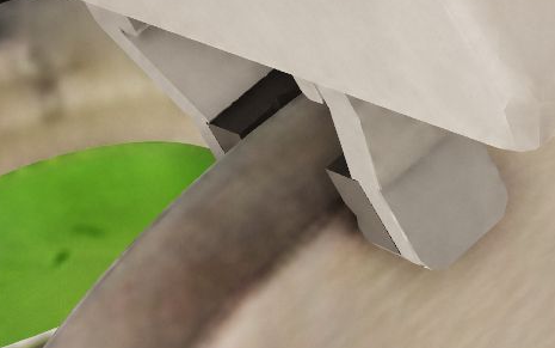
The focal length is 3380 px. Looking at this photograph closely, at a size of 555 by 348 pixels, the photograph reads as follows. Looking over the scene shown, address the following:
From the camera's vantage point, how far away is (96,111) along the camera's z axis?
1165 millimetres

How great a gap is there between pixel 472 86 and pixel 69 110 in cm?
77.1

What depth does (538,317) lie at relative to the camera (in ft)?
1.706

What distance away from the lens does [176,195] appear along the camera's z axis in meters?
1.132

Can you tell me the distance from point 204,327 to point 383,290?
0.032m

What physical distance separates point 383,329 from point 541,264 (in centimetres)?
2.9

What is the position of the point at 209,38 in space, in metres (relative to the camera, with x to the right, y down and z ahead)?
(-0.009, -0.019, 0.465)

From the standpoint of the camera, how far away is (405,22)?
406 millimetres

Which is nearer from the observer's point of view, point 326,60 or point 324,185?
point 326,60

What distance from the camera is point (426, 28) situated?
1.318 ft

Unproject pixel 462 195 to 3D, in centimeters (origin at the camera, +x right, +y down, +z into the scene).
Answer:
(2.7, 0.3, 48.7)

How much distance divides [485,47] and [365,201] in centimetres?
9.5

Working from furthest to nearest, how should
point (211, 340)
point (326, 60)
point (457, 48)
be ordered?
point (211, 340)
point (326, 60)
point (457, 48)

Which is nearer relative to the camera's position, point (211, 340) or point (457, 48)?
point (457, 48)

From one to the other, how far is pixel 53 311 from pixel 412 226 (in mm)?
630

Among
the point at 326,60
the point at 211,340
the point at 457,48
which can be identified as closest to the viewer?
the point at 457,48

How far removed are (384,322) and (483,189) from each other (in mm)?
30

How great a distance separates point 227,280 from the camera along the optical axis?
1.611 ft

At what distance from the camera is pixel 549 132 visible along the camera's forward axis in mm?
406

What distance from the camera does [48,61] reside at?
3.842 ft

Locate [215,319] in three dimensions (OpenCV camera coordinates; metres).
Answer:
(-0.009, 0.021, 0.487)

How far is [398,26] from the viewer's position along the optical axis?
408 millimetres
